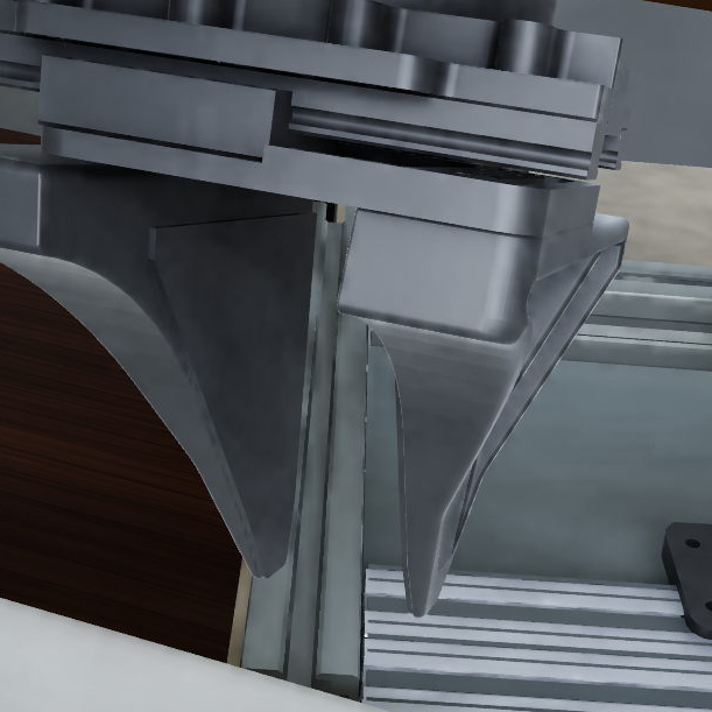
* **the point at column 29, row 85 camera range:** 167 millimeters.
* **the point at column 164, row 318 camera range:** 200 millimeters.
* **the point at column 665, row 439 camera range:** 645 millimeters.
